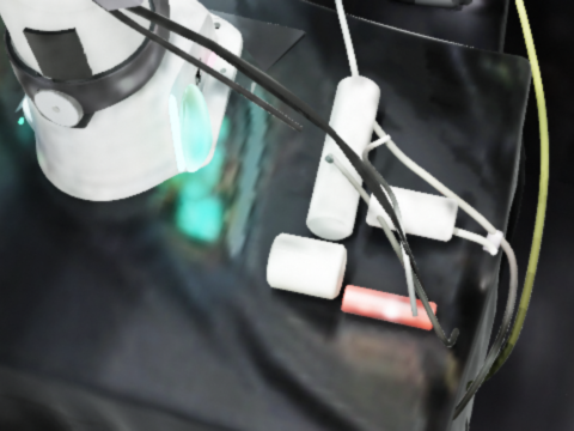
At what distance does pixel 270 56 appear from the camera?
0.917m

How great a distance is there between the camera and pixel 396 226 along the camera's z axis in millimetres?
731

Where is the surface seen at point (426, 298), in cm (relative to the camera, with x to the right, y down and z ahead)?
(10.5, 6.3, 73.9)

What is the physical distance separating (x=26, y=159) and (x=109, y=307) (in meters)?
0.170

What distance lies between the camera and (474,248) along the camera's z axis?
797mm

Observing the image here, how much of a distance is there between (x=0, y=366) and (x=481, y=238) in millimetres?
397

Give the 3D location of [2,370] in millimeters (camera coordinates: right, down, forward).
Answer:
(-229, 125, 792)

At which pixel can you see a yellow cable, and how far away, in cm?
[521, 311], 81.7 cm

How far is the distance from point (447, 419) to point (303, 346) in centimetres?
12.2

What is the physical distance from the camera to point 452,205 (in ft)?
2.529

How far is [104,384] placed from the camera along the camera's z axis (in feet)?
2.477

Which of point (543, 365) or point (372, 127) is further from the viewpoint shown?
point (543, 365)

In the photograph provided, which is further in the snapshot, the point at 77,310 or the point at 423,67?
the point at 423,67

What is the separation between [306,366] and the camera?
749mm

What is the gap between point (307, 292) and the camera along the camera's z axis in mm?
761

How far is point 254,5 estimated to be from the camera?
956 mm

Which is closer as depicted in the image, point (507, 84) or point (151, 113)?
point (151, 113)

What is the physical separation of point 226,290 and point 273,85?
228 millimetres

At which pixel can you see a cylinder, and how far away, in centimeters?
(299,267), 75.0 centimeters
